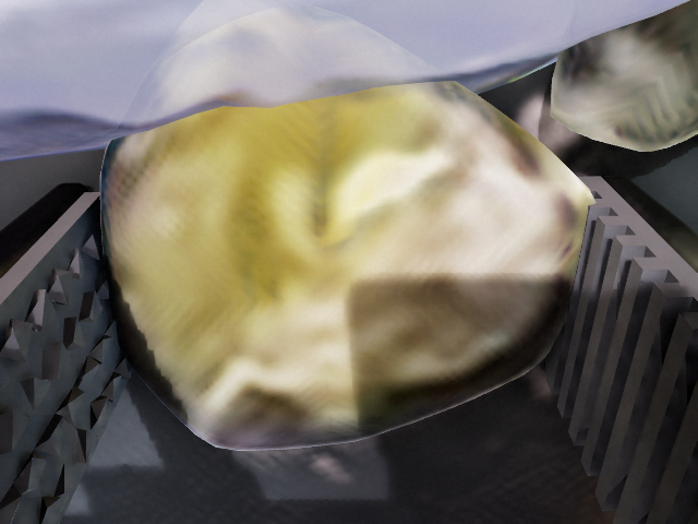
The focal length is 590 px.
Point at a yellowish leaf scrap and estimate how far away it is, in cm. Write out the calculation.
Position in the image: (225, 317)
Edges: (109, 296), (583, 237)
Apparent span = sqrt((583 - 109)^2 + (296 - 237)^2) = 478 px
Physical span ≈ 5.0 cm
Depth = focal length * physical span / apparent span = 590 * 5.0 / 478 = 6.2 cm
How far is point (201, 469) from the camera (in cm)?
9.0
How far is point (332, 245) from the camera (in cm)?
5.9
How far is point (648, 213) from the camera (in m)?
0.06
